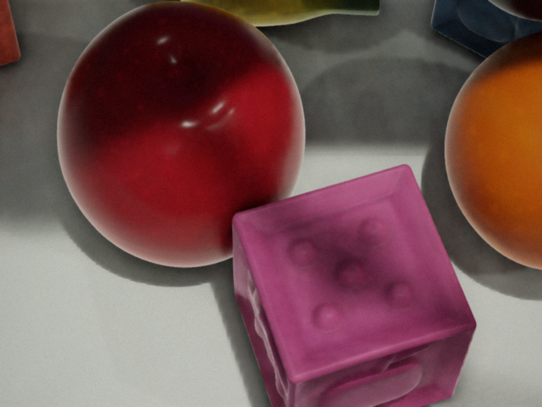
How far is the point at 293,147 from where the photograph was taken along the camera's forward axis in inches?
17.67

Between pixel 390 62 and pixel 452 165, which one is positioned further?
pixel 390 62

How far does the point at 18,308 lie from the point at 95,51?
0.09 m

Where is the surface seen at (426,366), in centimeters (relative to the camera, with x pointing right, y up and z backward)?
(4.5, -4.7, -44.1)

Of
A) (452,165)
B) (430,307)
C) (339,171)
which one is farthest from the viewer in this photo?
(339,171)

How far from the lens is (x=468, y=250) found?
48.6cm

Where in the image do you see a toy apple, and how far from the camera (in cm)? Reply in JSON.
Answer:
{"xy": [151, 97], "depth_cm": 42.8}

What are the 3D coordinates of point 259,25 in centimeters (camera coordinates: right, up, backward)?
(-0.4, 5.9, -51.2)

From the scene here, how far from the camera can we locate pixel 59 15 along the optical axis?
52.6cm

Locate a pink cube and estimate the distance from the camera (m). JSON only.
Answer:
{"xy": [393, 292], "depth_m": 0.421}

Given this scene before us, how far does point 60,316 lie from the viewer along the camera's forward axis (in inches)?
18.63

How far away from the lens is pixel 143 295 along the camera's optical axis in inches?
18.78

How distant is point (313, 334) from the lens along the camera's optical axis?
0.42m

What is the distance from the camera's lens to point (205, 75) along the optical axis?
0.43 metres

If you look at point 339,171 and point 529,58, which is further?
point 339,171

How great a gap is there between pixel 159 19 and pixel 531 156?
112 mm

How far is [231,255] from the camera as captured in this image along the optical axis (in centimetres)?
46.2

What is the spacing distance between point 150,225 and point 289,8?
0.10 m

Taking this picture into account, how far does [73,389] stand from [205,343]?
1.66 inches
